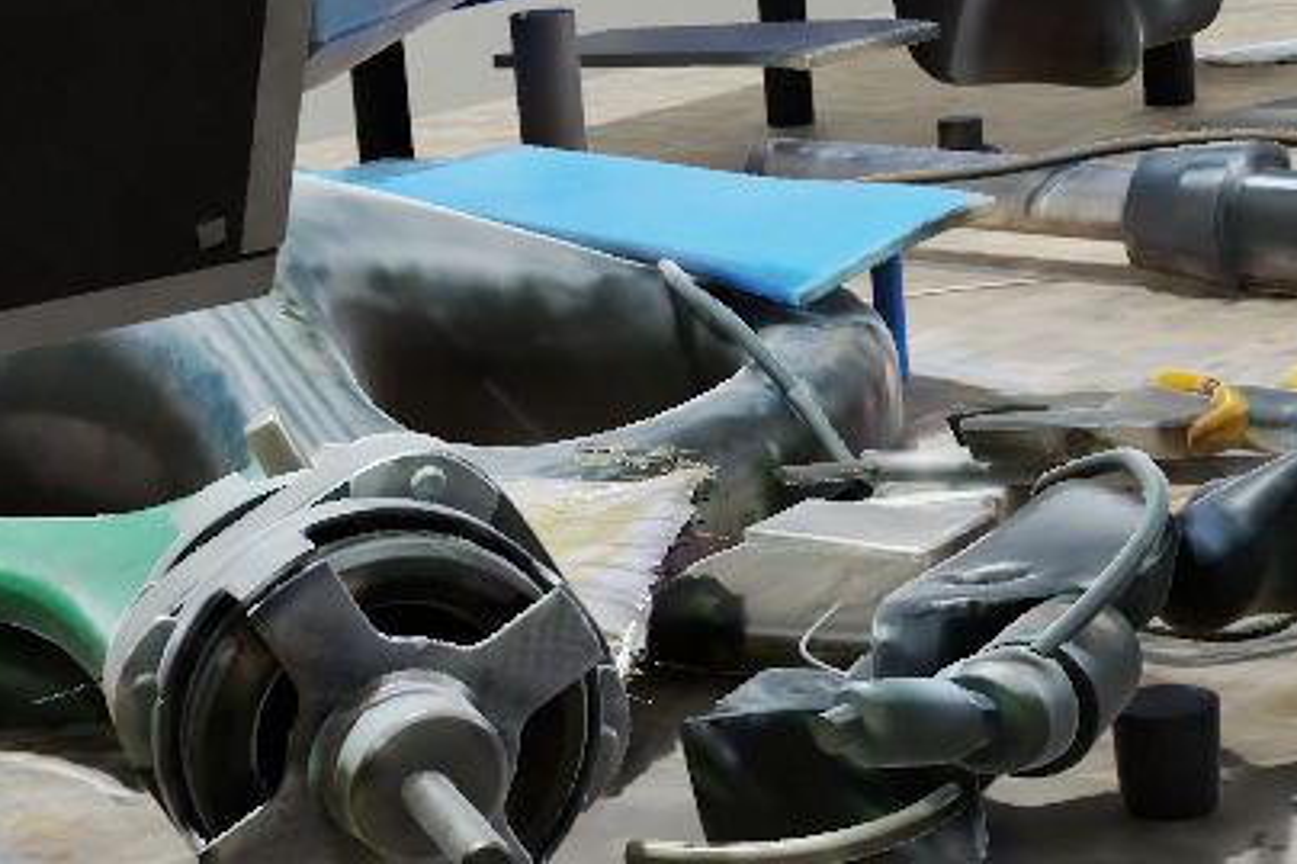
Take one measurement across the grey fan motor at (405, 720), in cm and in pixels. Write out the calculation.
Actual span ≈ 8.6 cm
Edge pixels: (173, 523), (557, 850)
Span in pixels = sqrt((557 - 173)^2 + (850 - 523)^2) = 504 px
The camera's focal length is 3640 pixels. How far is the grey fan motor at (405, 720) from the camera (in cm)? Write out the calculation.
Distance from the camera = focal length * actual span / span in pixels = 3640 * 8.6 / 504 = 62.1 cm
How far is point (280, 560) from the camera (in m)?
0.572
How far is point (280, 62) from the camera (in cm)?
39.6
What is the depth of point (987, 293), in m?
1.125
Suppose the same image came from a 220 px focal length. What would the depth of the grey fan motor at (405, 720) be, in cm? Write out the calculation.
Distance from the camera = focal length * actual span / span in pixels = 220 * 8.6 / 504 = 3.8 cm
